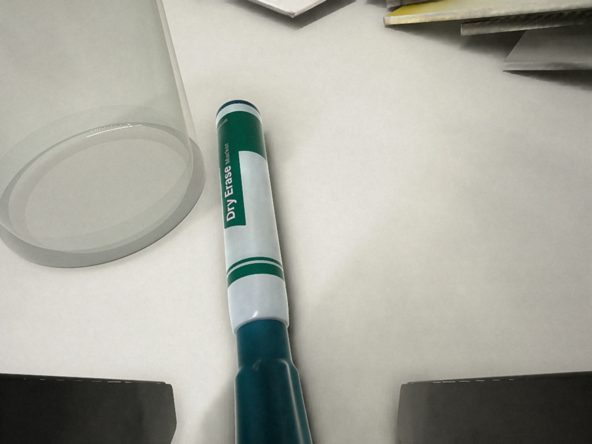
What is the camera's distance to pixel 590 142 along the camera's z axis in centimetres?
16.1

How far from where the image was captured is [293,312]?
11.4cm

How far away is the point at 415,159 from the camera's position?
0.157 meters

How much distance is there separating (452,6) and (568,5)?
2.33 inches

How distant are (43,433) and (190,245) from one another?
93mm

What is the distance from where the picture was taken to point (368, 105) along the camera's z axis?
0.182 m

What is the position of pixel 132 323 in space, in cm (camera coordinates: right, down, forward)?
(-5.0, 3.1, 11.3)

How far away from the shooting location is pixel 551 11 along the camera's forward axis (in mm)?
179

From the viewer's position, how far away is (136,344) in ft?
0.357

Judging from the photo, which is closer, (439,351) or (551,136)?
(439,351)

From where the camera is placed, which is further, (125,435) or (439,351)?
(439,351)

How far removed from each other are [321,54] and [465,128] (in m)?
0.095

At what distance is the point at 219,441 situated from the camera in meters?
0.093

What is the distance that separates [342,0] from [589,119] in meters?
0.176

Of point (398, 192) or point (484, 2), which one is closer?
point (398, 192)

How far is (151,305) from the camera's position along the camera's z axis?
0.117 metres

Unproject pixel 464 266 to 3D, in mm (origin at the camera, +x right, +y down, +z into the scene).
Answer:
(56, 15, 123)

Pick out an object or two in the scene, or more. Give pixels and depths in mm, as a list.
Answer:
- dry erase marker (239, 180): 125 mm
